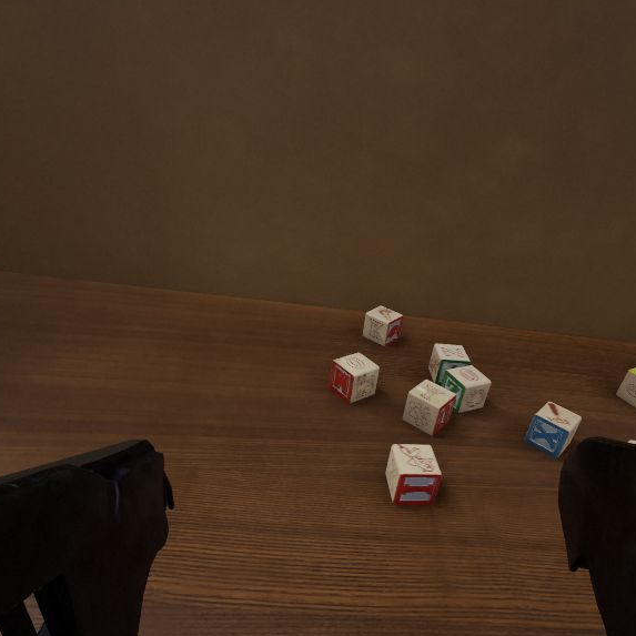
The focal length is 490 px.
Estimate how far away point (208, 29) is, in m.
0.437
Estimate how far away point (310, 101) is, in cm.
47.0
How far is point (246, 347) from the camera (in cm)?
48.3
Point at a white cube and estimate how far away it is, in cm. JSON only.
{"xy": [359, 383], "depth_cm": 42.0}
